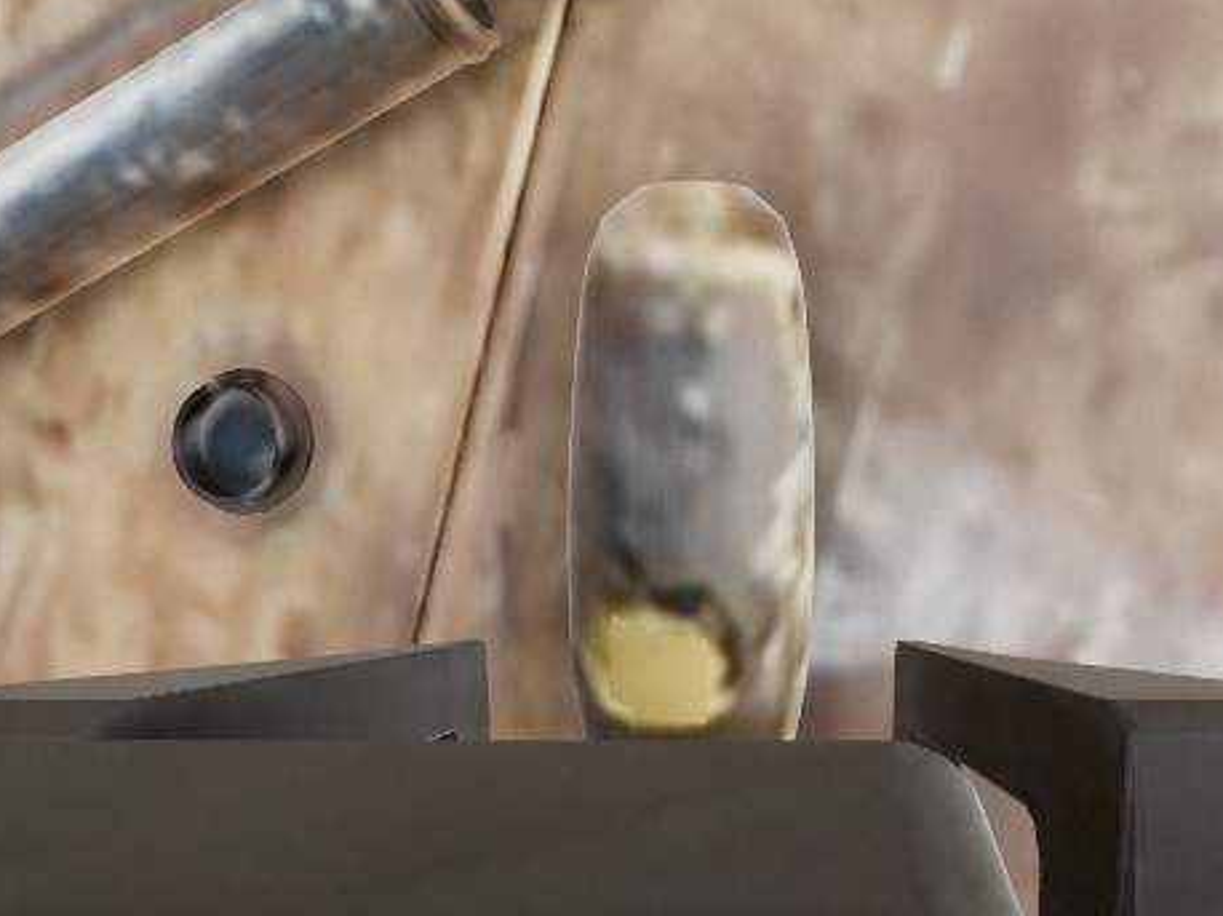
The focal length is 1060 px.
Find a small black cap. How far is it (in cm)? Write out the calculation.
Location: (233, 463)
Edge pixels: (193, 493), (296, 391)
Size in the image = √((296 − 193)² + (493 − 391)²) = 145 px
Physical size ≈ 2.4 cm
Distance = focal length × physical size ÷ size in the image = 1060 × 2.4 ÷ 145 = 17.5 cm
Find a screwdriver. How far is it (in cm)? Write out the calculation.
Location: (655, 369)
Edge pixels: (569, 460), (814, 460)
Size in the image = 814 − 569 = 245 px
Physical size ≈ 3.2 cm
Distance = focal length × physical size ÷ size in the image = 1060 × 3.2 ÷ 245 = 13.8 cm
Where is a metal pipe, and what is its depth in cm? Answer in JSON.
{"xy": [33, 244], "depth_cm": 16.6}
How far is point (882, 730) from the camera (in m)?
0.16
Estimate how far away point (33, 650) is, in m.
0.19
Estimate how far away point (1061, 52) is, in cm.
15.6
